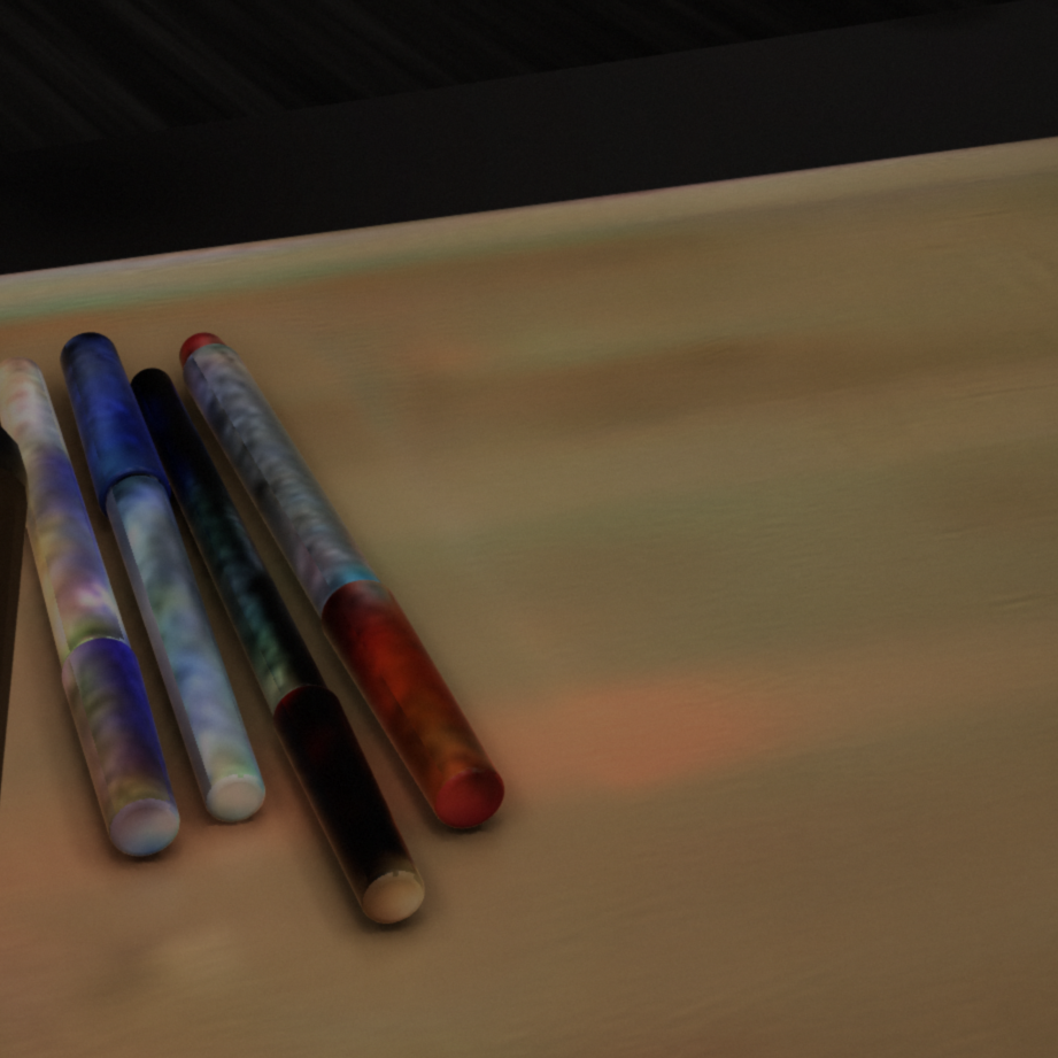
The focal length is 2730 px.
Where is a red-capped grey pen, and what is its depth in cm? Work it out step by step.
Pixel: (210, 387)
Edge pixels: (242, 484), (299, 451)
Apparent span = √((299 − 242)² + (484 − 451)²) = 66 px
Real span ≈ 1.2 cm
Distance = focal length × real span / apparent span = 2730 × 1.2 / 66 = 49.6 cm
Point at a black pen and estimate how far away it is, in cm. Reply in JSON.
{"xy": [303, 687], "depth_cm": 42.1}
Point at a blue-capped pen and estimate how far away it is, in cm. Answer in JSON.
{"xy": [161, 601], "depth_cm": 44.3}
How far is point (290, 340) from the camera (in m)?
0.540
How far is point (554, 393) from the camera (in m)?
0.522
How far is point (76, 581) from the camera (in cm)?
44.6
